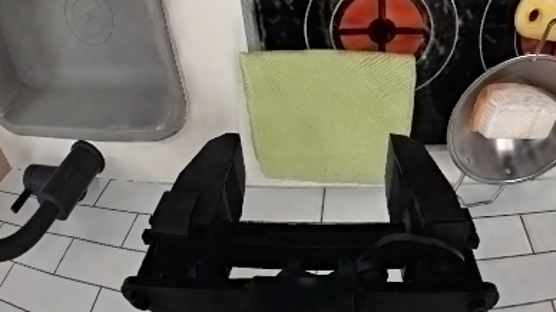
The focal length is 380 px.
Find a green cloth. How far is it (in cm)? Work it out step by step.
Pixel: (333, 105)
Edge pixels: (247, 113), (412, 119)
Size in the image = √((412 − 247)² + (119 − 113)²) = 165 px
Real size ≈ 10.9 cm
Depth = focal length × real size / size in the image = 380 × 10.9 / 165 = 25.1 cm
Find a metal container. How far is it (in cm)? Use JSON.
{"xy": [473, 150], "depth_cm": 24.6}
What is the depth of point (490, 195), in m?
0.274
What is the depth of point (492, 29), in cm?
21.4
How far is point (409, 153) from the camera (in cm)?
12.3
